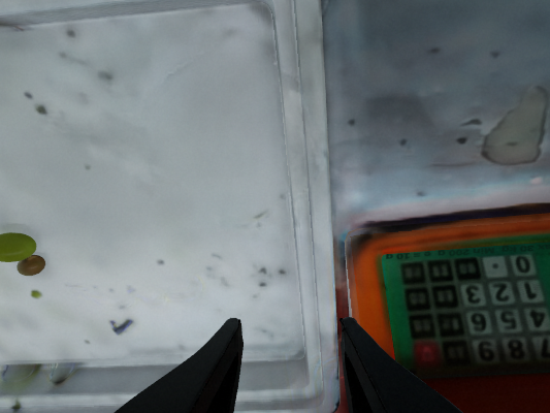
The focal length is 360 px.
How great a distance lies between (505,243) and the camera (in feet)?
0.733

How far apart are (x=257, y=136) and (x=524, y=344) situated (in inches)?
7.71

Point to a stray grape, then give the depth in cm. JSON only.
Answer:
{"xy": [37, 264], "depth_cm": 26.5}

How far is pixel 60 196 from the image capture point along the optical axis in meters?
0.251

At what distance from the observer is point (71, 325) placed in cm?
29.7

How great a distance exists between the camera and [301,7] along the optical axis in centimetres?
15.8

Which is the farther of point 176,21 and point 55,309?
point 55,309

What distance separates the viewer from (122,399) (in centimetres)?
28.5

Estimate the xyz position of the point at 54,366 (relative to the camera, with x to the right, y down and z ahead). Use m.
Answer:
(-0.184, 0.133, 0.315)

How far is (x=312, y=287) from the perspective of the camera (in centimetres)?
22.8

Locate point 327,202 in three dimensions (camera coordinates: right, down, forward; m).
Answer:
(0.029, -0.002, 0.195)

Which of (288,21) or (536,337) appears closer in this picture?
(288,21)

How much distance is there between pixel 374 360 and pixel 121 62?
20.2 centimetres

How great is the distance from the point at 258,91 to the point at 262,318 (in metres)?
0.166

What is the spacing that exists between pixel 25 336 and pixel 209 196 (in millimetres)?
204

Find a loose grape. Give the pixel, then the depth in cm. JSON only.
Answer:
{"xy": [20, 251], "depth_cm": 25.3}

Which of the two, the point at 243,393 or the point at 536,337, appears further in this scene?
the point at 243,393

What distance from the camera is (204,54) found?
20.6 cm

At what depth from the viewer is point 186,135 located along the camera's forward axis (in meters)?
0.226
